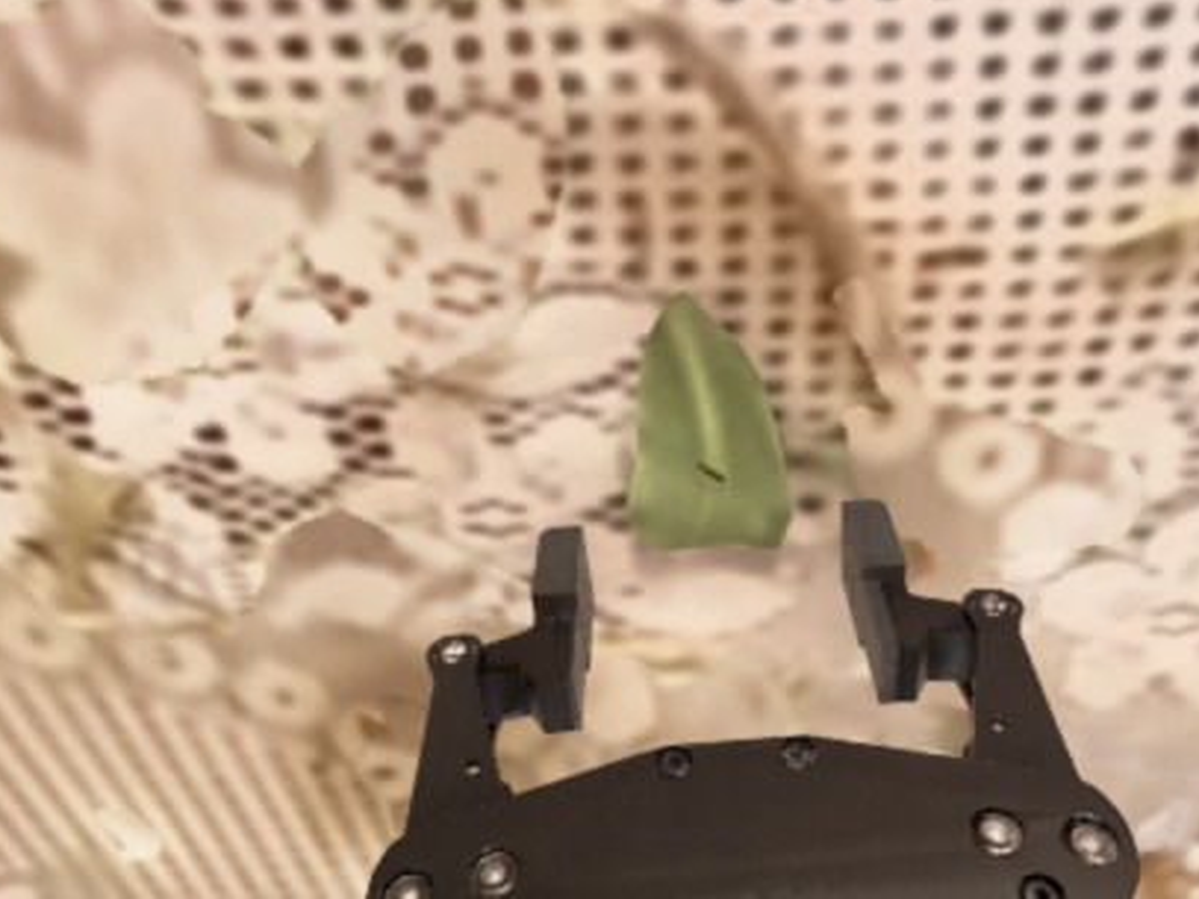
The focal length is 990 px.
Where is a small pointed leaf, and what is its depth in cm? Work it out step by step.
Position in the image: (732, 449)
Opposite edges: (637, 421), (774, 421)
Size in the image = 774 - 637 = 137 px
Actual size ≈ 2.6 cm
Depth = focal length · actual size / size in the image = 990 · 2.6 / 137 = 18.8 cm
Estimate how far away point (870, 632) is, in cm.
16.0
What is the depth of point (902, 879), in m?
0.113
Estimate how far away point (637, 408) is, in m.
0.190
